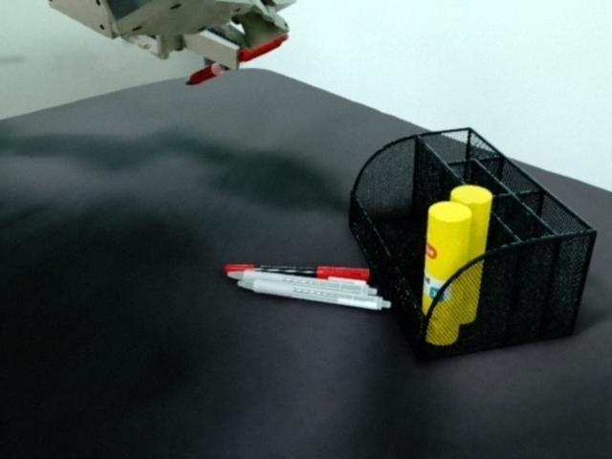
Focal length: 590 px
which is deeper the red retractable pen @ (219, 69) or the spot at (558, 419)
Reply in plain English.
The red retractable pen @ (219, 69) is further.
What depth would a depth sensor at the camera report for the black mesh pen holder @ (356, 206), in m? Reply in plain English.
That's 0.627 m.
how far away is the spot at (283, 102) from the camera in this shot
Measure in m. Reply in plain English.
Maybe 1.031 m.
